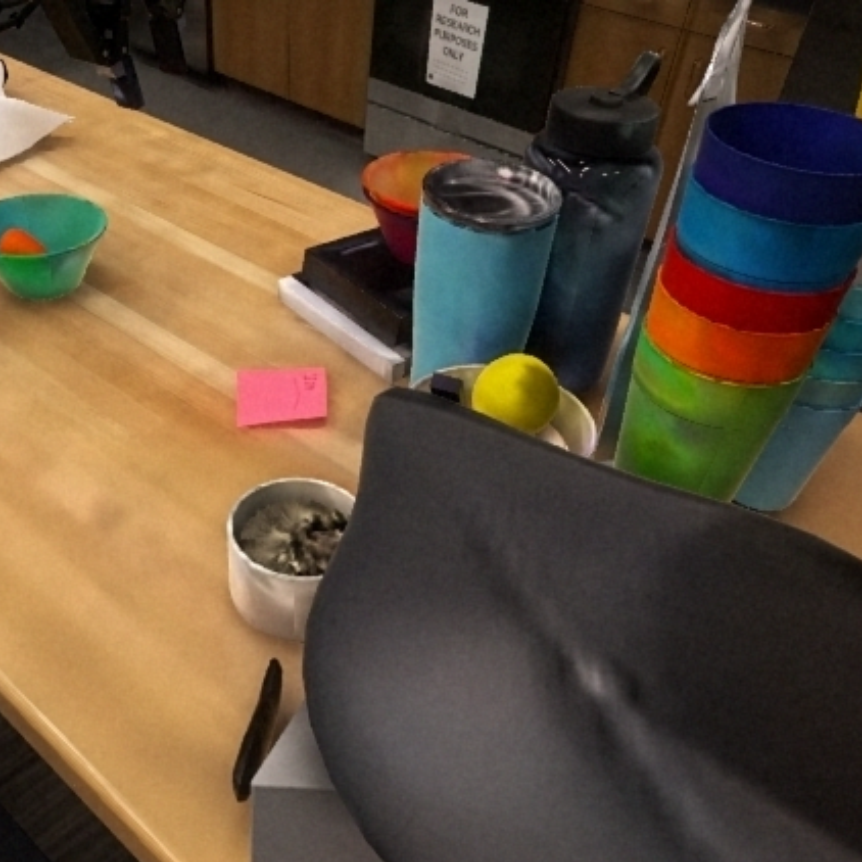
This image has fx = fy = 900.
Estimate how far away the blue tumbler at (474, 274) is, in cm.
56.7
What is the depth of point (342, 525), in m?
0.52
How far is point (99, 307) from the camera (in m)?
0.77
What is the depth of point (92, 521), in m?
0.58
